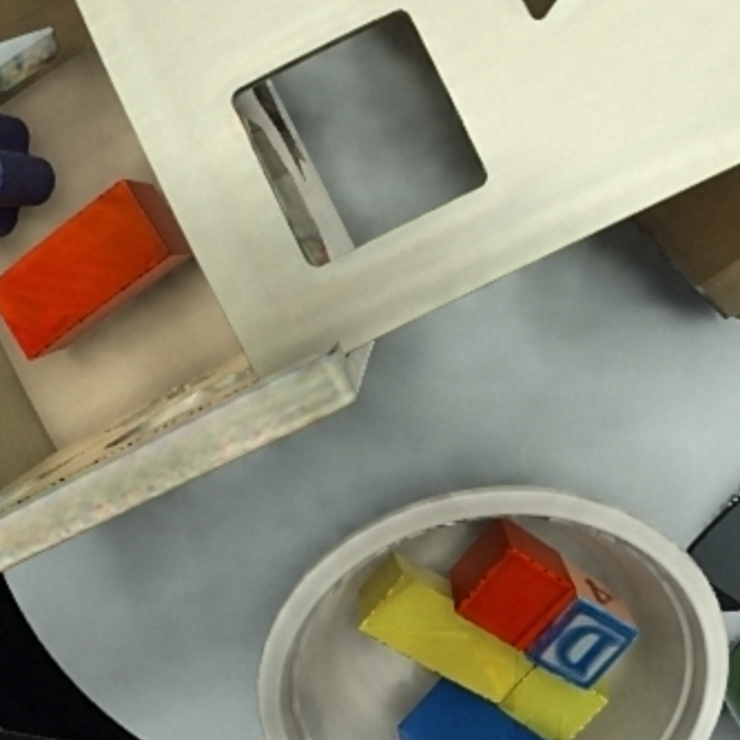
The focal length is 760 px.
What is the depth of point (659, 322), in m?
0.26
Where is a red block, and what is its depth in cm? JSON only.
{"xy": [85, 269], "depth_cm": 21.6}
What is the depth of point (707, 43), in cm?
12.4
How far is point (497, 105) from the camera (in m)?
0.13
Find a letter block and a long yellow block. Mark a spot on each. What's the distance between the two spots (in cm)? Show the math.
Letter block: pixel (572, 643), depth: about 23.8 cm
Long yellow block: pixel (399, 588), depth: about 24.2 cm
Gap across the image: about 6.1 cm
Depth gap = 24.2 - 23.8 = 0.4 cm
Straight-line distance = sqrt(gap across the image^2 + depth gap^2) = sqrt(6.1^2 + 0.4^2) = 6.1 cm
